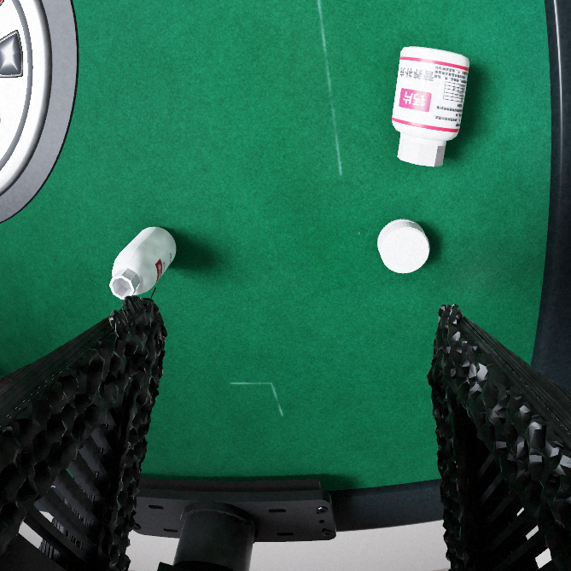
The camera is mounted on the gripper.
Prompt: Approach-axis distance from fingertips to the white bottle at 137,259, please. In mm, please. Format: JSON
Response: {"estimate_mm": 112}

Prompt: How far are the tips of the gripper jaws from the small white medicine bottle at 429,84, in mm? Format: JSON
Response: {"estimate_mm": 151}

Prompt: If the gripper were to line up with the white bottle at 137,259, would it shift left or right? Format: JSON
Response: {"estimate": "left"}

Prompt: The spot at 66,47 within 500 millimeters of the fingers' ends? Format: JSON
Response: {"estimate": true}

